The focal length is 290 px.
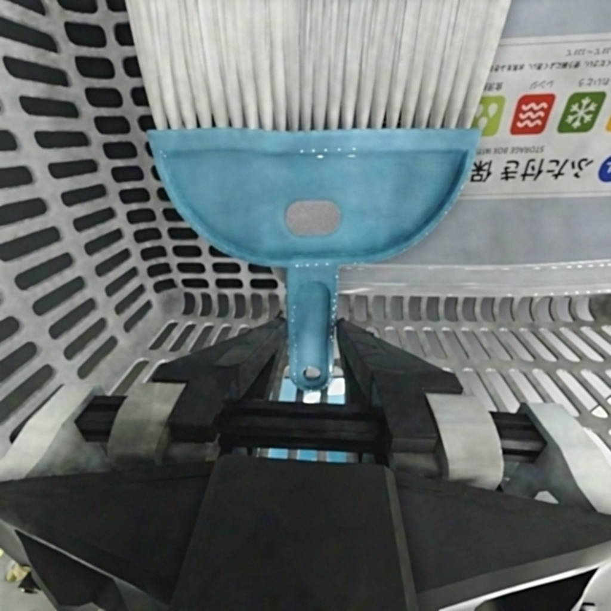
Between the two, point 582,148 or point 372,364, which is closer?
point 372,364

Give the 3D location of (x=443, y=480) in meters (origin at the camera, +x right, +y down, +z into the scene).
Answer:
(0.027, 0.035, 0.057)

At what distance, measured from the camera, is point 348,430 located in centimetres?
7.9

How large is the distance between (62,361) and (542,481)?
0.221m

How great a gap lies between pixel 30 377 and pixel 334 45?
1.415ft

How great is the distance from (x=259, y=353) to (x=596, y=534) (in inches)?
3.69

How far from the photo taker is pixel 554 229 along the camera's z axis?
131 mm

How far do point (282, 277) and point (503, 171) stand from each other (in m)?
0.107

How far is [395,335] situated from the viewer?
0.896 ft

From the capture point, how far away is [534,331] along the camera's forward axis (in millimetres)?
222

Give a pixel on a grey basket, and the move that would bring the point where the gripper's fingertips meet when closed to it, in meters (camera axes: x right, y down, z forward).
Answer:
(17, 123), offset (-0.141, -0.095, -0.022)

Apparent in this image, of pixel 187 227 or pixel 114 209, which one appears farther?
pixel 187 227

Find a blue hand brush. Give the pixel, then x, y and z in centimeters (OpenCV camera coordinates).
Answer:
(298, 205), at (-0.3, -4.3, 12.5)

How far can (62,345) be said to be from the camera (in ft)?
0.539

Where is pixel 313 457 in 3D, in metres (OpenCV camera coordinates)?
(0.010, 0.188, 0.358)

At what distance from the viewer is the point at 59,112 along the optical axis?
0.193m

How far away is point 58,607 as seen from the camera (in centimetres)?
6.0

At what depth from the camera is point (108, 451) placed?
68 millimetres

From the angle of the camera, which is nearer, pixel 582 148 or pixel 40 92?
pixel 582 148
